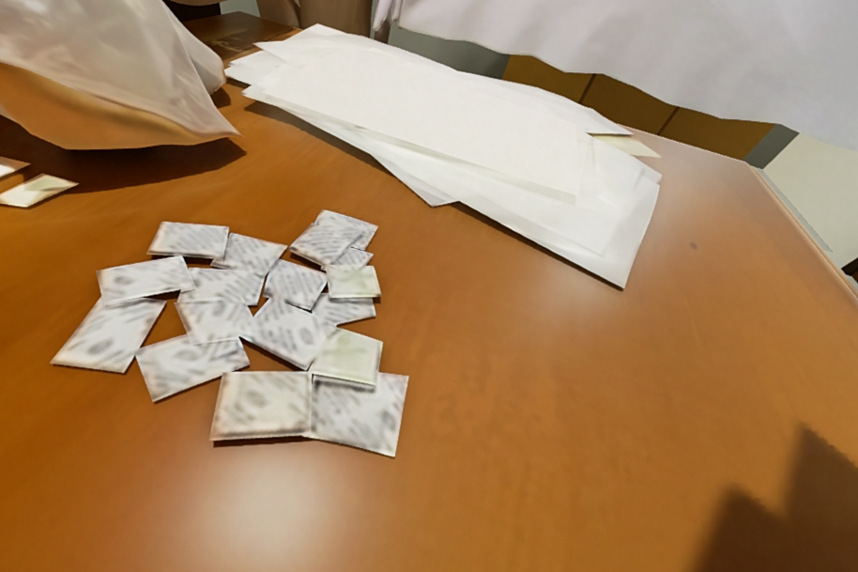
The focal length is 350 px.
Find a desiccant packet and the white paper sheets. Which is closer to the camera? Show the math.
Desiccant packet: at (97, 340), depth ≈ 15.1 cm
White paper sheets: at (372, 82), depth ≈ 36.4 cm
Compare the depths: 15.1 < 36.4
Closer: desiccant packet
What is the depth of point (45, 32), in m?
0.18
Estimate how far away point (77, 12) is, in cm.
19.1
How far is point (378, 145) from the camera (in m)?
0.30
